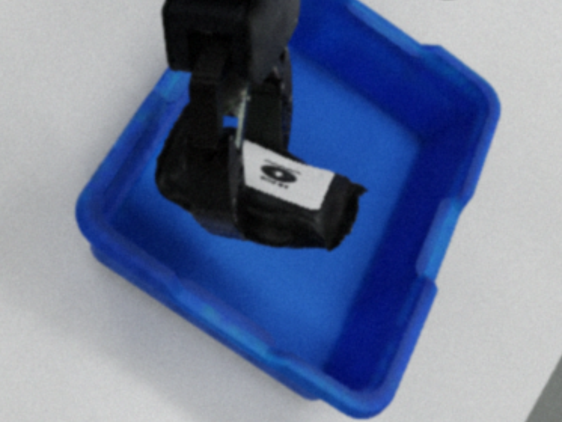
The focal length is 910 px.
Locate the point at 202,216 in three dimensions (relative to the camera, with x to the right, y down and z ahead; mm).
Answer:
(-45, 3, 527)

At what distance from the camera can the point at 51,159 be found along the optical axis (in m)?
0.645

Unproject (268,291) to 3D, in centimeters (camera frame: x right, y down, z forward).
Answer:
(-0.9, 5.9, 67.4)

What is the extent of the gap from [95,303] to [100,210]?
8.8 cm

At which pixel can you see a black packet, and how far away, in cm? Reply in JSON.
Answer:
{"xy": [279, 178], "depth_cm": 56.6}

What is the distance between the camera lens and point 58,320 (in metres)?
0.600

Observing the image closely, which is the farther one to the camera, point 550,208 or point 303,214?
point 550,208

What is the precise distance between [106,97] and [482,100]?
304 millimetres

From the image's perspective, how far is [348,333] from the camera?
674 millimetres

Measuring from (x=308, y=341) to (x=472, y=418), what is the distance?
145 millimetres

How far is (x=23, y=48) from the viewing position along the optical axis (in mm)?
671

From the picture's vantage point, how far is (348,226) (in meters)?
0.565

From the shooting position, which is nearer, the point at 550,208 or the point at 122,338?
the point at 122,338

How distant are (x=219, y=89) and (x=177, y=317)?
215mm

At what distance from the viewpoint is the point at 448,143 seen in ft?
2.488

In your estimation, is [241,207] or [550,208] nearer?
[241,207]

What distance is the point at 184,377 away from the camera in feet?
2.041

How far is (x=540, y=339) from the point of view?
0.770 metres
